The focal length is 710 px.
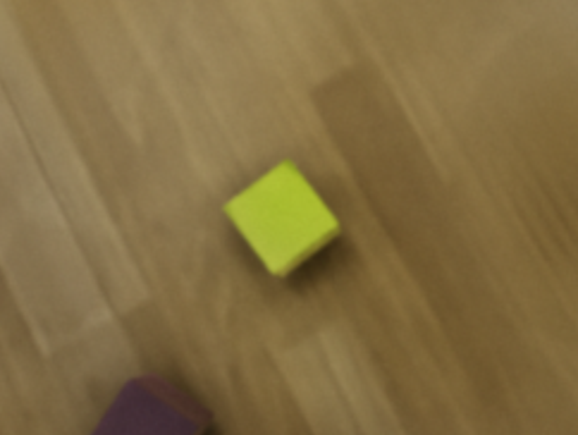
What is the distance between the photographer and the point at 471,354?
0.235 m

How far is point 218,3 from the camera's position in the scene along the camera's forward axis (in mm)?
260

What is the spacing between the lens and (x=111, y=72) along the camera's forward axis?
26.0 cm

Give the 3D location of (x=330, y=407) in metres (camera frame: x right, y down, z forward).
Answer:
(0.014, 0.063, 0.238)

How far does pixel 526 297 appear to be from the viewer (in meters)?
0.236

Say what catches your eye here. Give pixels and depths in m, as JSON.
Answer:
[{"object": "yellow cube", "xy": [283, 218], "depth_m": 0.221}]

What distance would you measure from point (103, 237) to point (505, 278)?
13.8 cm

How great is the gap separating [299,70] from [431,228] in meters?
0.073

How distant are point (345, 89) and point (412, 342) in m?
0.091

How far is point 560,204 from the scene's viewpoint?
0.238 m

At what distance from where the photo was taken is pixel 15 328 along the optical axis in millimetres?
252

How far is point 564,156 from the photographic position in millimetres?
240

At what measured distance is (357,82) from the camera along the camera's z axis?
0.823 feet

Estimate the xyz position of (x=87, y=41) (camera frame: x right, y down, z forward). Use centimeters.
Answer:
(-7.1, -6.3, 26.2)
